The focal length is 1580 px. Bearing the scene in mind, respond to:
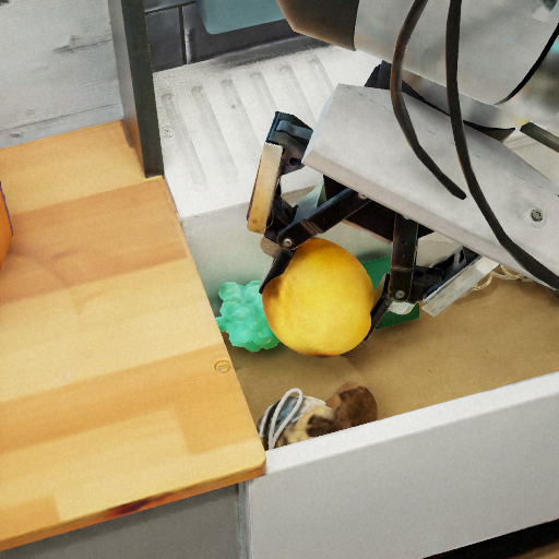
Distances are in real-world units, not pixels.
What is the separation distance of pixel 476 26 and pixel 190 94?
14.13 inches

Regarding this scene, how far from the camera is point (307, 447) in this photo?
2.629ft

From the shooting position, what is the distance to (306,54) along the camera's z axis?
953 mm

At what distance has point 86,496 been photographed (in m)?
0.77

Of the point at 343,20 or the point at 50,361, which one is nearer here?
the point at 343,20

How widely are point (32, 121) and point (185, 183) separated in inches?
3.76

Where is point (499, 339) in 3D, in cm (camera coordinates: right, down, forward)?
(13.1, 3.5, 93.7)

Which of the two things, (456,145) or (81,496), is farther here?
(81,496)

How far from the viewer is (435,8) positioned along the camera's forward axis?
59.5 cm

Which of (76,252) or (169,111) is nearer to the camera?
(76,252)

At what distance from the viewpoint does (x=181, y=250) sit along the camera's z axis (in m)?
0.86

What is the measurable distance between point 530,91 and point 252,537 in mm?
328

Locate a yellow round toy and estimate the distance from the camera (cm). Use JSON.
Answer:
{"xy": [313, 305], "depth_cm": 85.3}

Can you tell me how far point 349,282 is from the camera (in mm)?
856

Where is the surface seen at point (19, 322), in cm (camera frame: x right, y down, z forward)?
(-13.8, 2.3, 83.4)

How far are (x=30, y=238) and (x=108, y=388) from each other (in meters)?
0.11

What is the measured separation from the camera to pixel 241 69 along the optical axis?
0.95 m

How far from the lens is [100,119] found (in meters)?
0.92
